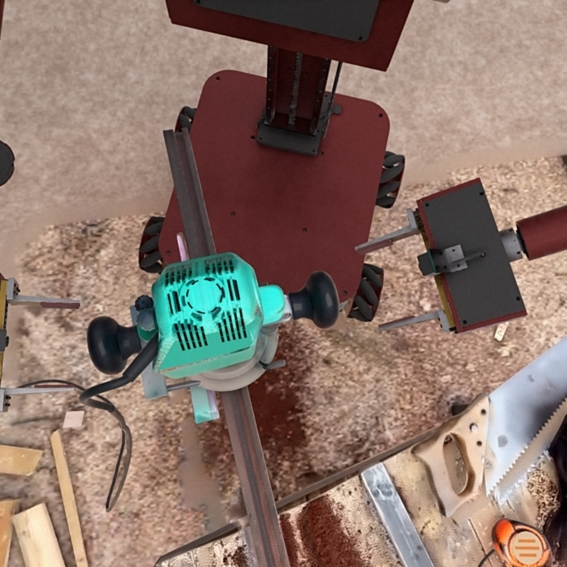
In this image, which is closer: the hand saw at column 503, row 412 or the pale yellow offcut plank at column 26, row 527? the hand saw
Is it the grey metal bar at column 378, row 490 or the thin tan wooden strip at column 67, row 494 that's farther from the camera? the thin tan wooden strip
Is the long brown beam at column 239, row 401 more remote from the camera than the green plunge router at column 195, row 313? yes
From the camera's point of view, is the orange tape measure at column 532, row 545 more than 200 cm away? no
Could you figure out which of pixel column 336, row 5 and pixel column 513, row 447 is farther away? pixel column 513, row 447
Q: distance between the thin tan wooden strip at column 67, row 494 and the hand saw at column 503, row 412? around 128.5 cm
Along the viewing direction, how far away is pixel column 355, row 169? around 147.3 cm
